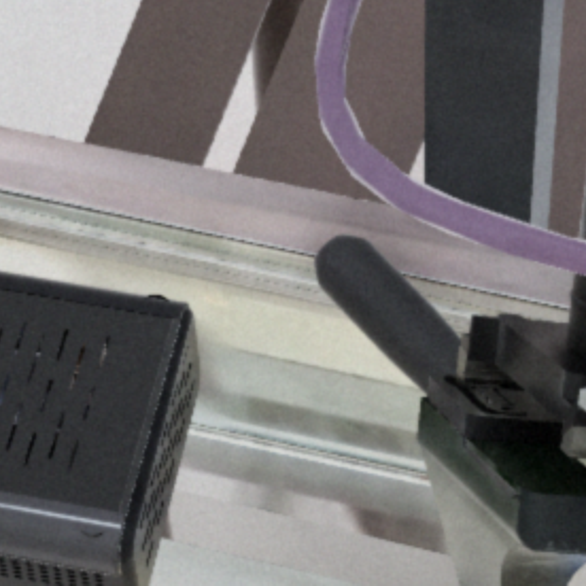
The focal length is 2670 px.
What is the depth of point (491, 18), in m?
0.928
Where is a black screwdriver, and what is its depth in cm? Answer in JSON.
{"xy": [391, 319], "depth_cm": 77.2}
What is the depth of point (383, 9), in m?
1.258
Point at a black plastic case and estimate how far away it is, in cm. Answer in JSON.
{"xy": [98, 491], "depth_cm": 71.0}
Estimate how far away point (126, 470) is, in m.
0.713
